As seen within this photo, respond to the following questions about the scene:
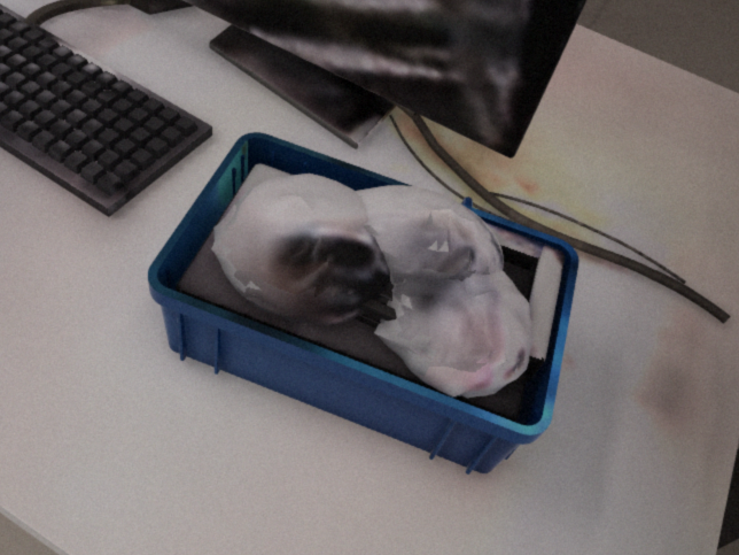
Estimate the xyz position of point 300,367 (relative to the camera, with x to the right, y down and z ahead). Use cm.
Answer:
(-4.6, 6.0, 46.7)

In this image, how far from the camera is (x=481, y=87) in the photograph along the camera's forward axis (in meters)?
0.572

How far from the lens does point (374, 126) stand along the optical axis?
691 millimetres

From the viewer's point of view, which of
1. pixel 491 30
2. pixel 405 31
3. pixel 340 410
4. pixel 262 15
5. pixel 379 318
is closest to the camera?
pixel 379 318

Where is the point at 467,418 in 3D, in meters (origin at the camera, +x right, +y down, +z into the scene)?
(0.060, 0.087, 0.436)

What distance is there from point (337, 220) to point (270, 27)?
0.268 m

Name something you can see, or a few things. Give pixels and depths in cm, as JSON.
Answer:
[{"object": "keyboard", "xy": [28, 89], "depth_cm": 62.3}, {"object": "cables", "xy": [468, 180], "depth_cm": 66.7}]

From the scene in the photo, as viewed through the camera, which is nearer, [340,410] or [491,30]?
[340,410]

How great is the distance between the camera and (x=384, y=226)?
1.526 feet

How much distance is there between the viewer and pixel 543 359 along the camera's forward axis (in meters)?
0.463

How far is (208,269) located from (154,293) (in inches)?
1.70

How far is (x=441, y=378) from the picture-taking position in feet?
1.450

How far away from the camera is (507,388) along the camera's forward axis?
0.461m

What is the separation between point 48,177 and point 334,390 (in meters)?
0.318

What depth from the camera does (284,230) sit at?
0.450m

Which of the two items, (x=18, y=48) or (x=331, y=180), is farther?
(x=18, y=48)

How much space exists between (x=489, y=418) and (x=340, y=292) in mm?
120

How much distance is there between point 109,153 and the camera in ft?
1.950
